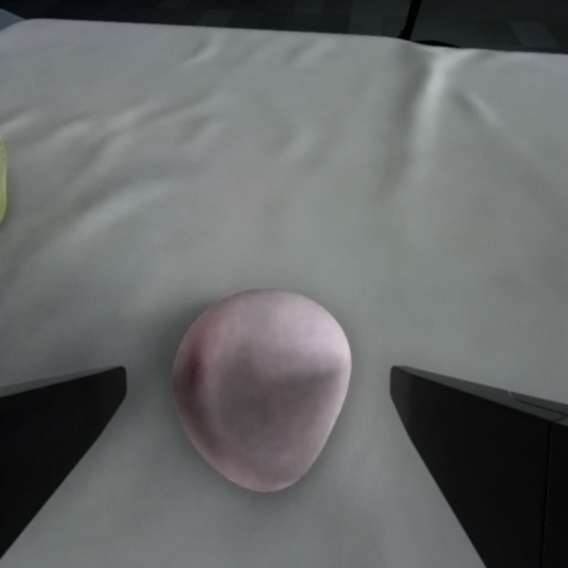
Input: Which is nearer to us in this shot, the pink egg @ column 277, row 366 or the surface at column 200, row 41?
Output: pink egg @ column 277, row 366
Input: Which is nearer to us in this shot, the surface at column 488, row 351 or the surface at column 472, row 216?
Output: surface at column 488, row 351
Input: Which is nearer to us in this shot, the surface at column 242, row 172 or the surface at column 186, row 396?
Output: surface at column 186, row 396
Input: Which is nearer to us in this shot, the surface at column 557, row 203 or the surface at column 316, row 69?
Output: surface at column 557, row 203
